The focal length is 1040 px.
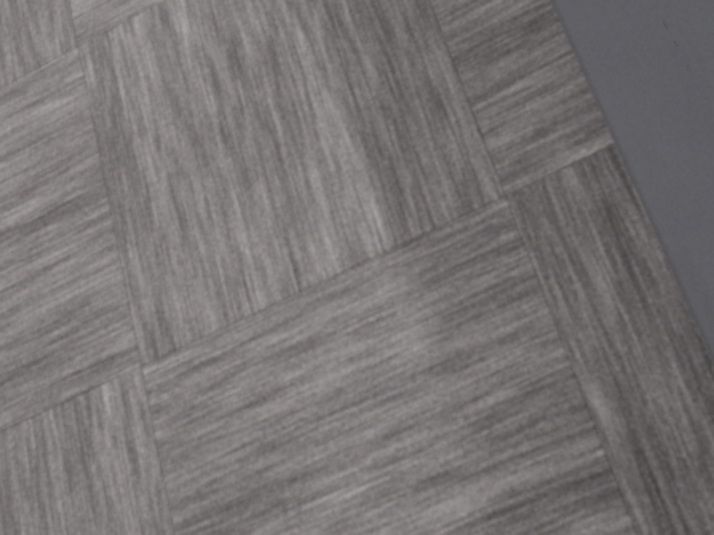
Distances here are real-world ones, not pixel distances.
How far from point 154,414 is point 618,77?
1.04 metres

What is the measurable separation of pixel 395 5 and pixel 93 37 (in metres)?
0.47

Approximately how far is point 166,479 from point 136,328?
19.7 centimetres

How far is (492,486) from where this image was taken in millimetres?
1098

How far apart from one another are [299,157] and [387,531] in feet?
1.54

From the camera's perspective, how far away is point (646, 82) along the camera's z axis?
345 mm

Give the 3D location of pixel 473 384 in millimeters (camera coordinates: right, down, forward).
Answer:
(128, 127, 1137)

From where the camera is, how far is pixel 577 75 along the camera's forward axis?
1.18 m

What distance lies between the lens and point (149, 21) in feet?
4.88

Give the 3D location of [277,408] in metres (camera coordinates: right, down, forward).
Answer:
(-0.090, 0.161, 1.233)

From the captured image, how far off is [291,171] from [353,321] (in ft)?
0.72

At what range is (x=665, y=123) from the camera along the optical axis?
33.8 cm

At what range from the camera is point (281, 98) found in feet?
4.44

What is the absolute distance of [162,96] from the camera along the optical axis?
1.44 m

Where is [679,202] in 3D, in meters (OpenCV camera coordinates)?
(0.105, -0.021, 0.329)

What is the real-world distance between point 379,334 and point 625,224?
308 mm

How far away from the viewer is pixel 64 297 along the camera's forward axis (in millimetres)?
1412

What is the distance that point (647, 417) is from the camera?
1045 mm
